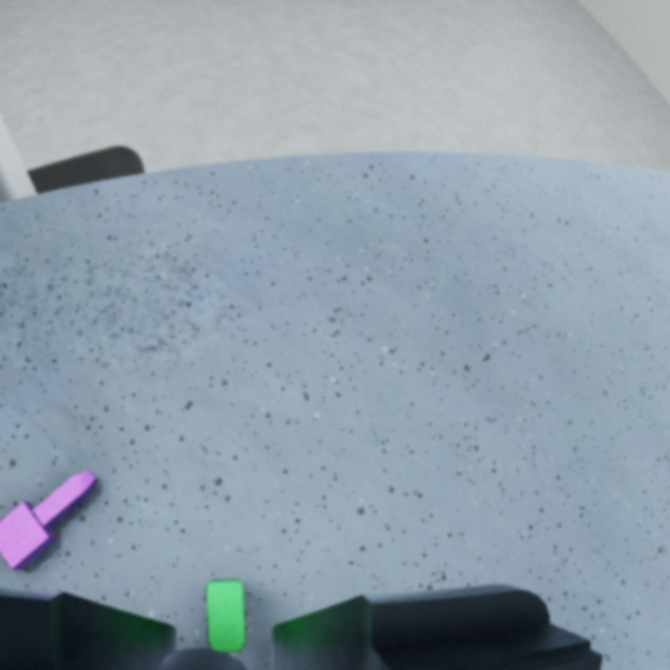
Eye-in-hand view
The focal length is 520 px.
> Looking at this photo, what's the depth of the key at 16,540? A rough figure will do.
From the lens, the key at 16,540 is about 15 centimetres away.
> I'm wondering how far point 664,516 is from the key at 16,540. A rough figure will do.
The 3D distance between the key at 16,540 and point 664,516 comes to 28 centimetres.
> I want to know how far point 664,516 is from the camera. A rough figure will do.
The picture puts point 664,516 at a depth of 21 centimetres.
> How far is point 357,41 from point 138,161? A rough figure will do.
Straight-line distance, point 357,41 to point 138,161: 103 centimetres.
> Estimate the camera's range to point 501,85. A rough figure will do.
From the lens, point 501,85 is about 159 centimetres away.
